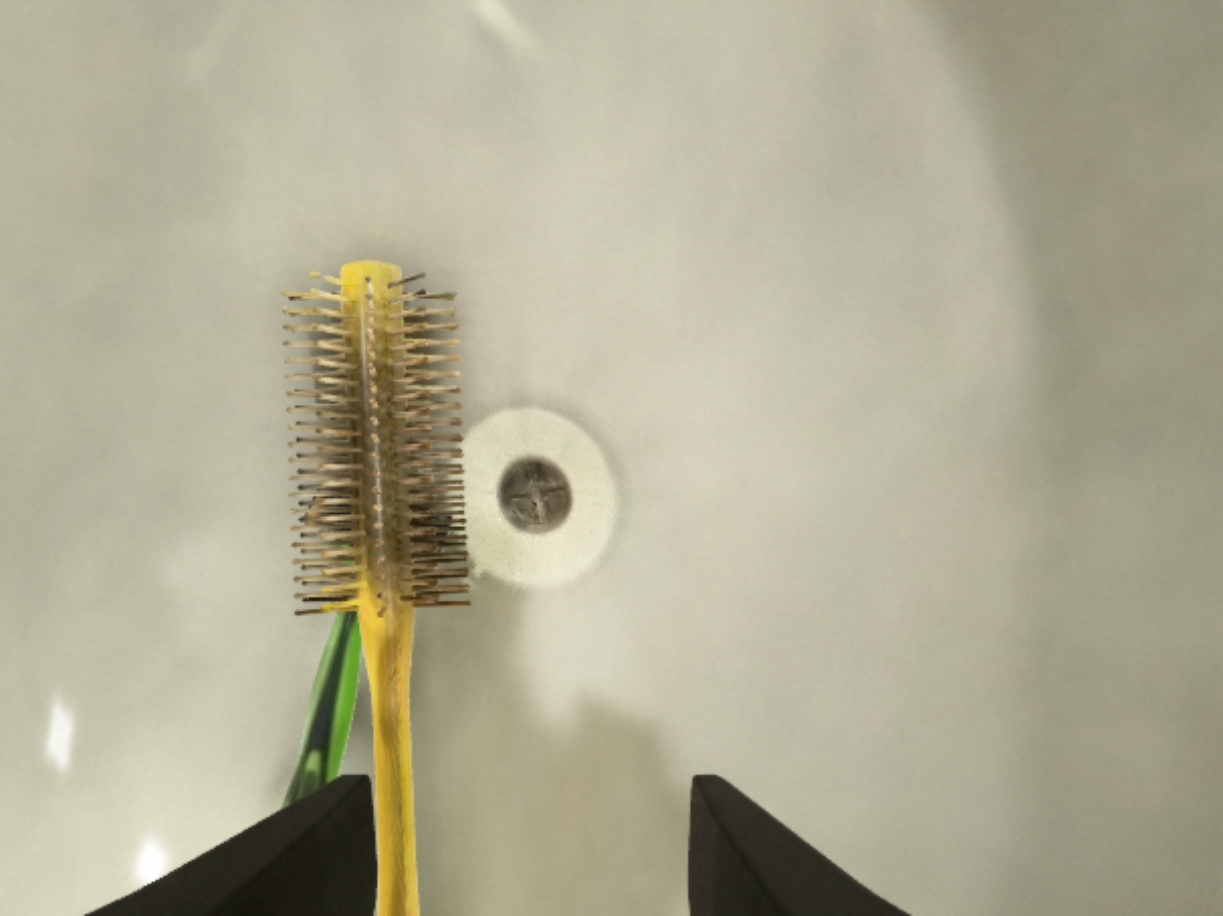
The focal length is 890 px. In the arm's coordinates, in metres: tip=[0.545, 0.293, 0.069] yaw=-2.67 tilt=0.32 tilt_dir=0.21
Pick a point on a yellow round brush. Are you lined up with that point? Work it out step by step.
Yellow round brush: pixel (376, 444)
Spot straight below the gripper: (730, 516)
Gap right in the image ≈ -0.084 m
Gap up in the image ≈ 0.018 m
Image right, in the arm's axes = (cos(yaw), sin(yaw)) = (cos(-2.67), sin(-2.67)) = (-0.891, -0.454)
Image up, in the arm's axes = (-sin(yaw), cos(yaw)) = (0.454, -0.891)
Move = gap right × image right + gap up × image up = -0.084 × (-0.891, -0.454) + 0.018 × (0.454, -0.891) = (0.083, 0.022) m
Target = tip + move = (0.545, 0.293) + (0.083, 0.022) = (0.628, 0.315) m
Distance to move = √(0.083² + 0.022²) = 0.086 m
Lined up (within 0.02 m)? 0.086 ≥ 0.02, so no
